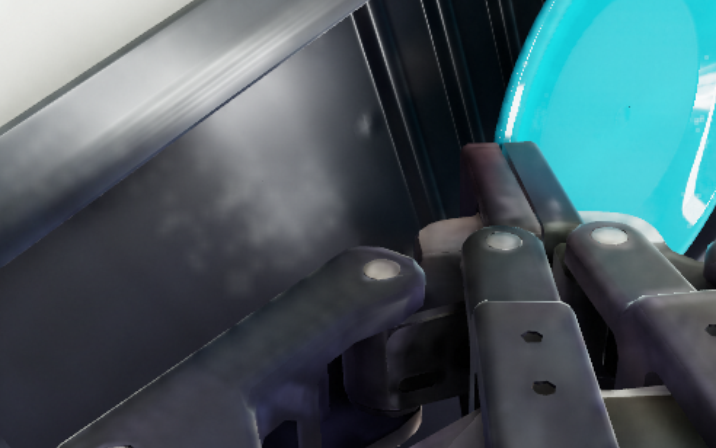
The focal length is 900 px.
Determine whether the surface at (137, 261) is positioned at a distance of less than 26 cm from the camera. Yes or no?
Yes
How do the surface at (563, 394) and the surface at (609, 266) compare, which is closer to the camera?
The surface at (563, 394)
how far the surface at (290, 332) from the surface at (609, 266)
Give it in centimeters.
4.4 cm
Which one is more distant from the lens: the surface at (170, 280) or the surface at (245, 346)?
The surface at (170, 280)
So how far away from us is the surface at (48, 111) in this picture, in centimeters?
11.4 cm
